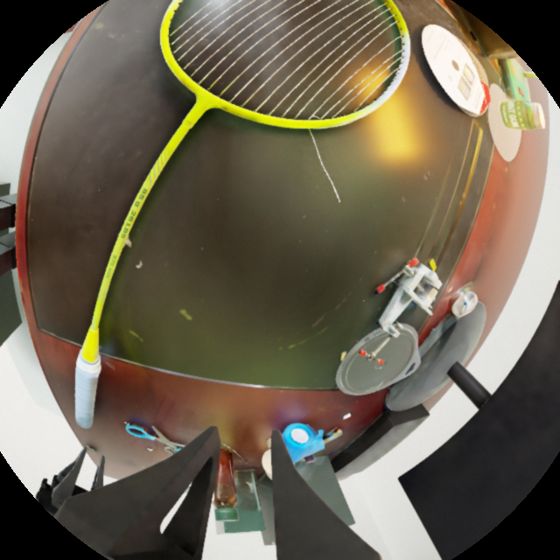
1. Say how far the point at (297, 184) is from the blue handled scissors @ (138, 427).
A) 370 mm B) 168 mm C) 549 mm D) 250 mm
A)
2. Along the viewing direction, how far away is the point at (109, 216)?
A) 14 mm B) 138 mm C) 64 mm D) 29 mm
B)
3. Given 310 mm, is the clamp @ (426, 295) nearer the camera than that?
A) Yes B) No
A)
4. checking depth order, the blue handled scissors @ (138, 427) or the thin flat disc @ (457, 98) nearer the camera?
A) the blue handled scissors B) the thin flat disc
B)
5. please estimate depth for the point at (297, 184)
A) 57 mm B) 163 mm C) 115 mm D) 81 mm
B)
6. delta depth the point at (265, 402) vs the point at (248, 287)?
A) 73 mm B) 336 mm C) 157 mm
A)
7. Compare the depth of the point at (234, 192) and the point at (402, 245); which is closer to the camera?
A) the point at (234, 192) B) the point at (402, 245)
A)
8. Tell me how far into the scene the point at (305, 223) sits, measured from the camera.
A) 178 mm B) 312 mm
A)
